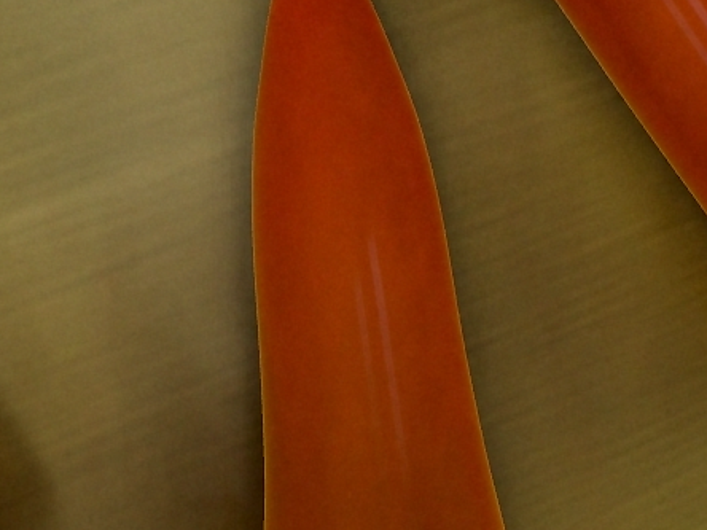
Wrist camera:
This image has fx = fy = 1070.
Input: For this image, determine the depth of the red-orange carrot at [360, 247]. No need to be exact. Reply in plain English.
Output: The scene depth at the red-orange carrot at [360, 247] is 15 cm.
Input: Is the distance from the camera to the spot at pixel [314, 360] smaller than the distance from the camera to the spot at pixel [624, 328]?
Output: yes
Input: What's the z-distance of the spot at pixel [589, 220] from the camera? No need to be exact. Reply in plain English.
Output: Seen from the camera, the spot at pixel [589, 220] lies at a depth of 19 cm.
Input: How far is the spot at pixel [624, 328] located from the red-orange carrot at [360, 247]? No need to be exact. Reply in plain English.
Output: In the real scene, the spot at pixel [624, 328] and the red-orange carrot at [360, 247] are separated by 7 cm, point to point.
